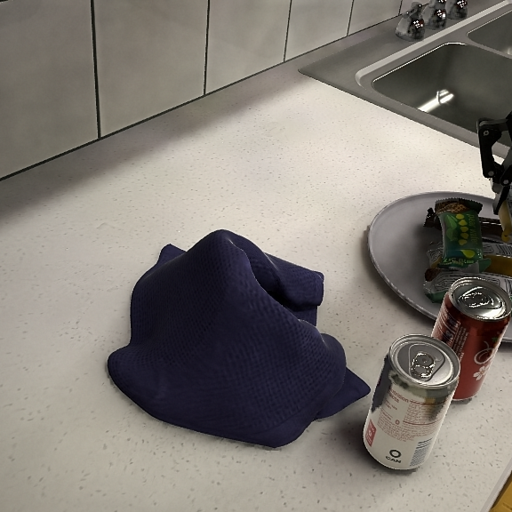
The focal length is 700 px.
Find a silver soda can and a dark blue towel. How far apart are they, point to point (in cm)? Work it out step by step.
Silver soda can: pixel (399, 444), depth ≈ 53.4 cm
Dark blue towel: pixel (238, 310), depth ≈ 52.9 cm
Gap in the image plane ≈ 16.1 cm
Depth gap = 53.4 − 52.9 = 0.5 cm
Straight-line distance = √(gap in the image plane² + depth gap²) = √(16.1² + 0.5²) = 16.1 cm
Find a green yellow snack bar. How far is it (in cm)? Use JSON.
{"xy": [465, 234], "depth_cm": 76.1}
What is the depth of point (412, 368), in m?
0.508
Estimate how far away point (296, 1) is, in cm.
113.1
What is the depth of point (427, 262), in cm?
78.3
